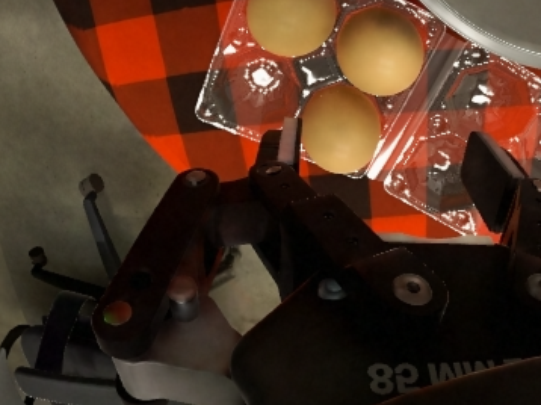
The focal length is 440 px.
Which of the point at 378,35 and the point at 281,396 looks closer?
the point at 281,396

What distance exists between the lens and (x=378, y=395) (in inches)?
2.46

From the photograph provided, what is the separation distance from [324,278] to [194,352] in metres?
0.030

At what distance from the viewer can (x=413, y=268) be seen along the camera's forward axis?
75mm

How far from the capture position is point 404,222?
12.33 inches

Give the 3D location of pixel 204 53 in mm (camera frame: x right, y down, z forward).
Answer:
(-41, -89, 256)

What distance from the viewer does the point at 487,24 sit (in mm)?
165

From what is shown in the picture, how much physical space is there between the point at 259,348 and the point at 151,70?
23.2 centimetres

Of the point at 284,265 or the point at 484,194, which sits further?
the point at 484,194

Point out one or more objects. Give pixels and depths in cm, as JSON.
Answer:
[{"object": "egg", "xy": [331, 139], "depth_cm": 21.1}]

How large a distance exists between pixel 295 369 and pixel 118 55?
0.813ft

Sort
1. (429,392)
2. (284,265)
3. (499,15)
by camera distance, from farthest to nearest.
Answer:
(499,15) > (284,265) > (429,392)

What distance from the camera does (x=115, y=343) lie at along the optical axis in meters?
0.069

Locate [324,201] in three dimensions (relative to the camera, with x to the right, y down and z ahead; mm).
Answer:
(12, 0, 97)

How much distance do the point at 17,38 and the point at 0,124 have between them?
0.938ft

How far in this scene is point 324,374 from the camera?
6.6cm

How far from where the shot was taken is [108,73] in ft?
0.878

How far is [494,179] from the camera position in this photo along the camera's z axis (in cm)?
13.0
